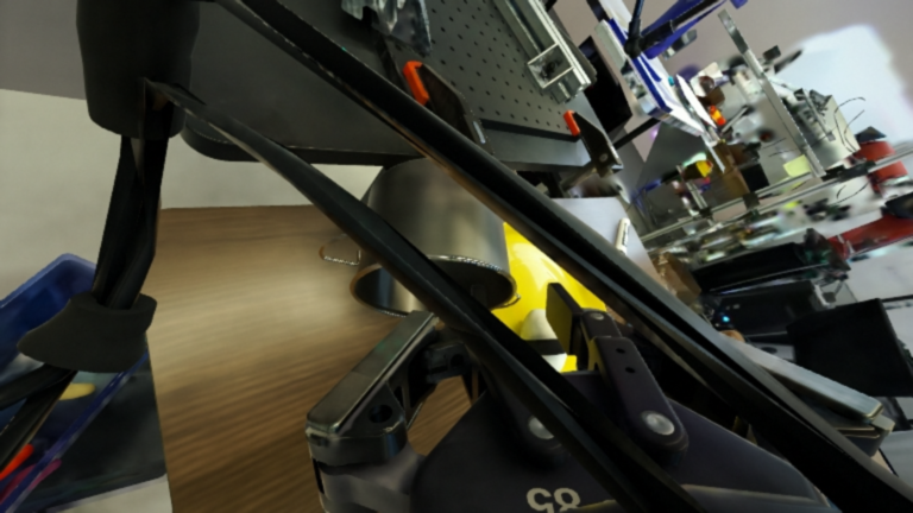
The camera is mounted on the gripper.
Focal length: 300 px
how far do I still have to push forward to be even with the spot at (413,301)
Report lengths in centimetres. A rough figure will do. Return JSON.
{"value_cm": 5}
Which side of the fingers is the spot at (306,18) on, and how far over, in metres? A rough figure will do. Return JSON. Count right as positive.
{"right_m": -0.15}
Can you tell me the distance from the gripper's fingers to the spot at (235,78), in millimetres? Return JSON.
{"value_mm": 202}
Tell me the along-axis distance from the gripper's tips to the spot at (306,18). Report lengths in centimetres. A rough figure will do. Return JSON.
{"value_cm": 11}
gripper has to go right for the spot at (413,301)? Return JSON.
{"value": false}
